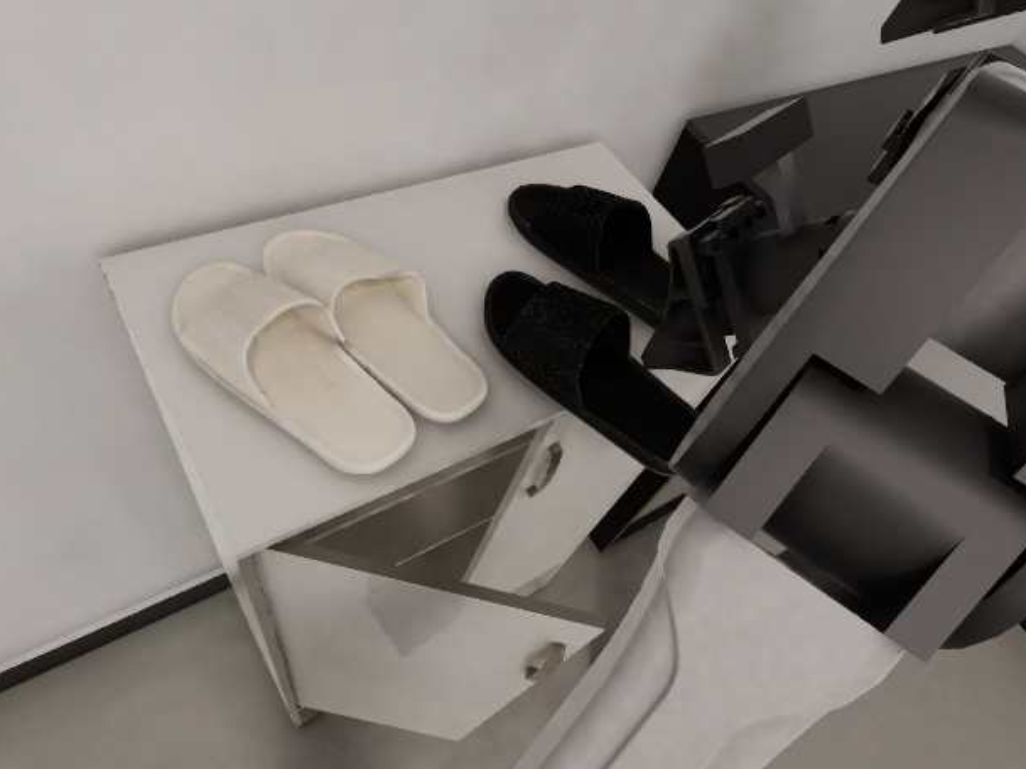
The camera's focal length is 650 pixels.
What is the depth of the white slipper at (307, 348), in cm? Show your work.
Real size ≈ 10.0 cm
Edge pixels: (261, 412), (332, 315)
Apparent size = √((332 − 261)² + (412 − 315)²) = 120 px
Depth = focal length × real size ÷ apparent size = 650 × 10.0 ÷ 120 = 54.2 cm
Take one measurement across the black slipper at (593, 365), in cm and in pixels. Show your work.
Real size ≈ 10.6 cm
Edge pixels: (563, 407), (629, 316)
Apparent size = √((629 − 563)² + (407 − 316)²) = 112 px
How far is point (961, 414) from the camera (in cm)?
16.8
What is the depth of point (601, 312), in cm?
57.5
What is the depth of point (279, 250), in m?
0.60
